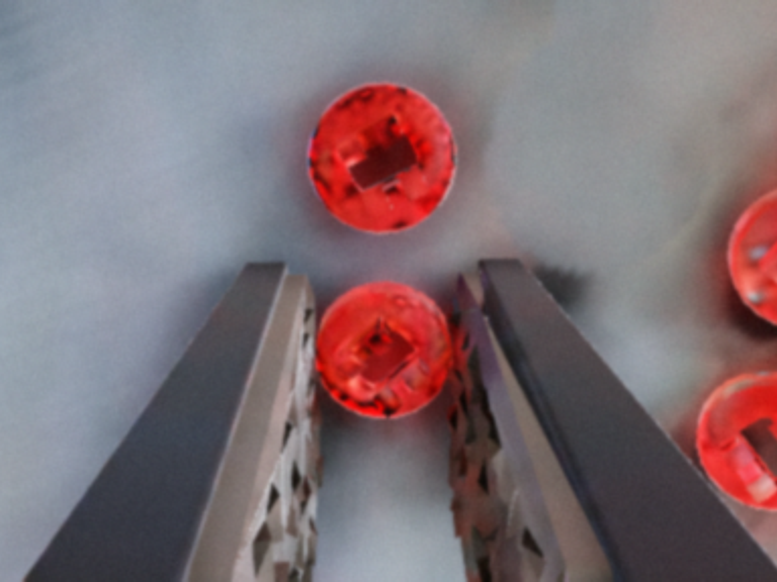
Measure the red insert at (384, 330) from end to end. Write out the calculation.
True span ≈ 1.3 cm
Endpoints: (384, 281), (384, 418)
Span in the image = 418 - 281 = 137 px
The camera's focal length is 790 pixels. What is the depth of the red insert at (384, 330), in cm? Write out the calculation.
Depth = focal length × true span / span in the image = 790 × 1.3 / 137 = 7.5 cm
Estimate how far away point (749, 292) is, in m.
0.072
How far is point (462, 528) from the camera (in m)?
0.072
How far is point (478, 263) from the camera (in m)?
0.076
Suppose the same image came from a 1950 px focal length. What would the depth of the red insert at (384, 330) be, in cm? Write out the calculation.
Depth = focal length × true span / span in the image = 1950 × 1.3 / 137 = 18.5 cm
